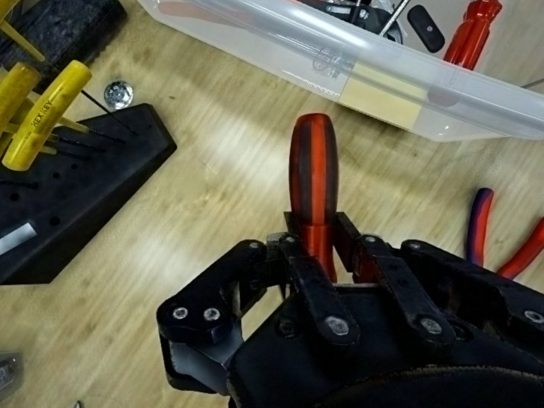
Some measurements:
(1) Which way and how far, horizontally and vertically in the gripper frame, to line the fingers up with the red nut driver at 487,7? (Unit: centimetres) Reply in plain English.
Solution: The in-plane displacement from the gripper axis to the red nut driver at 487,7 amounts to 17.4 centimetres right and 16.4 centimetres up.
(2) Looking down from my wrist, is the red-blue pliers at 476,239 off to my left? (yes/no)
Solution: No.
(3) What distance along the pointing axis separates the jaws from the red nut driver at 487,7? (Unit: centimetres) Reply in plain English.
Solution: Counting only the direction the gripper points, the red nut driver at 487,7 is ahead of the jaw tips by 12.3 centimetres.
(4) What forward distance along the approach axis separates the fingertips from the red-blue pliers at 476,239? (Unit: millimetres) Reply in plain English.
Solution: In the gripper's forward direction, the gap from the tips to the red-blue pliers at 476,239 measures 65 millimetres.
